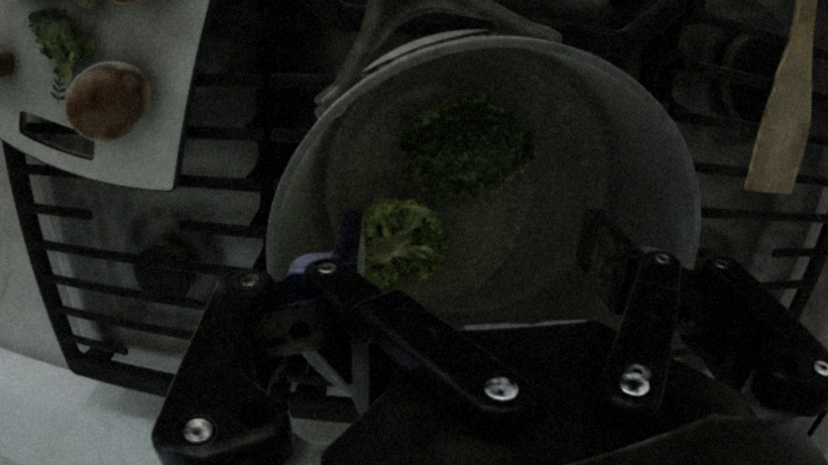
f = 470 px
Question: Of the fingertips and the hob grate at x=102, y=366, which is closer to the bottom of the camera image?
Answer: The hob grate at x=102, y=366 is closer to the bottom edge than the fingertips.

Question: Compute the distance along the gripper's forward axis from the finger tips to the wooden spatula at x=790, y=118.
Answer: About 10.8 centimetres, forward only.

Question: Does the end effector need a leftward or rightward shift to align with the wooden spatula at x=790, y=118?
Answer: I'd say right.

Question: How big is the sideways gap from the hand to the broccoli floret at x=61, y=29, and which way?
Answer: Should be 23.5 centimetres to the left.

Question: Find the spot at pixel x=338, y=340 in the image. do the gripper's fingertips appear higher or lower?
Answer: The gripper's fingertips are higher in the image.

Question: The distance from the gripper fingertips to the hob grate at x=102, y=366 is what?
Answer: My estimate: 40.9 centimetres.

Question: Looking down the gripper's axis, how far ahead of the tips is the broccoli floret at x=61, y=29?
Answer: Roughly 10.0 centimetres.

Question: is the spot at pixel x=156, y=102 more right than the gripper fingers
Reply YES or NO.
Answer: NO.

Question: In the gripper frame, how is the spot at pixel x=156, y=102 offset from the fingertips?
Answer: You'd move 17.9 centimetres to the left, 2.4 centimetres up and 12.1 centimetres forward.

